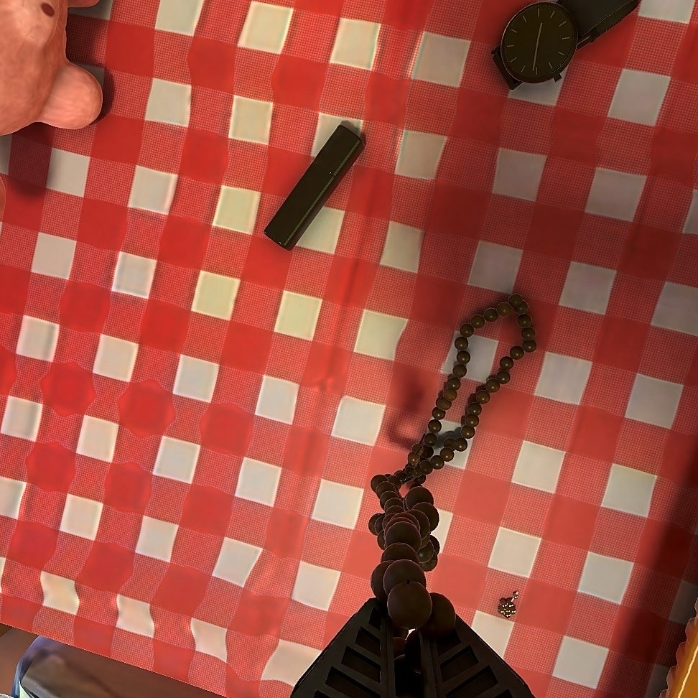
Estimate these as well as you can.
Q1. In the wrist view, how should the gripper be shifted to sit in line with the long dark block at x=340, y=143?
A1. 0.018 meters to the left and 0.079 meters up.

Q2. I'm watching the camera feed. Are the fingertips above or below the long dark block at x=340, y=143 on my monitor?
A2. In the picture, the fingertips are below the long dark block at x=340, y=143.

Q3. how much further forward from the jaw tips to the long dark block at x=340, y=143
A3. About 0.243 meters, forward only.

